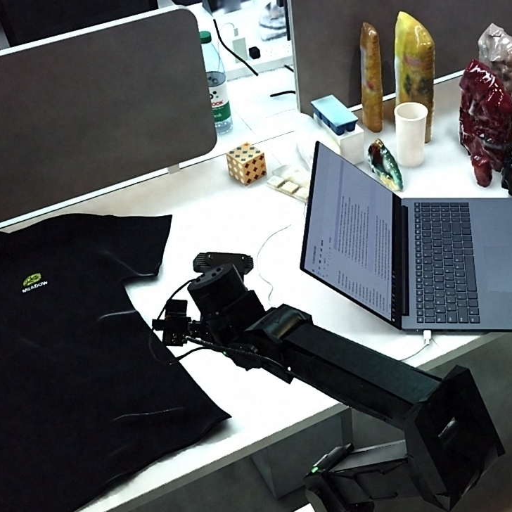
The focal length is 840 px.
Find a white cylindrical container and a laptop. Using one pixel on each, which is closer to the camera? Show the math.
White cylindrical container: pixel (410, 136), depth ≈ 167.4 cm
Laptop: pixel (420, 259), depth ≈ 149.8 cm
Compare the depths: 149.8 < 167.4
Answer: laptop
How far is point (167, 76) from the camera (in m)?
1.596
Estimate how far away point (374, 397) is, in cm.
83.0
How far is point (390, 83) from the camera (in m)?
1.884
